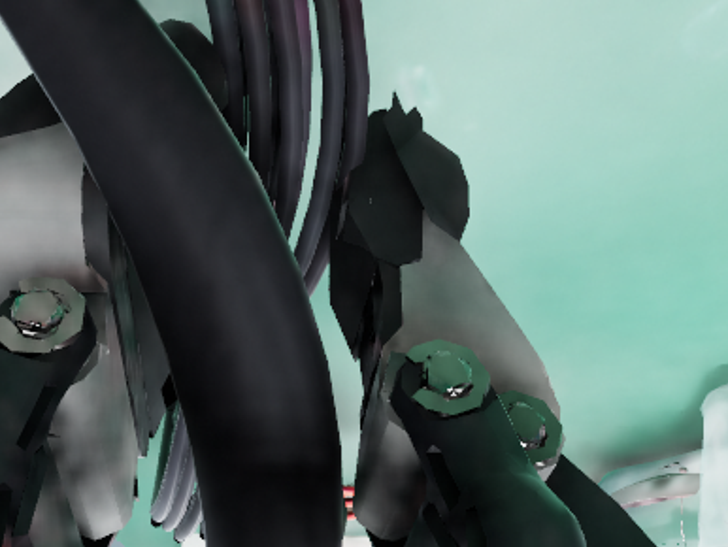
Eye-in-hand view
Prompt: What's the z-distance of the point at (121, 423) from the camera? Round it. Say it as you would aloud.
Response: ten centimetres

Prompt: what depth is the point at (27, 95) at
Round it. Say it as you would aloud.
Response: eight centimetres

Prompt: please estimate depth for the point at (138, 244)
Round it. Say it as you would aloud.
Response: eight centimetres

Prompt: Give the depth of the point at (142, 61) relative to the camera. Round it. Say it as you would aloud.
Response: eight centimetres

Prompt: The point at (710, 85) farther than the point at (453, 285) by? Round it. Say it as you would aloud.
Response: sixteen centimetres

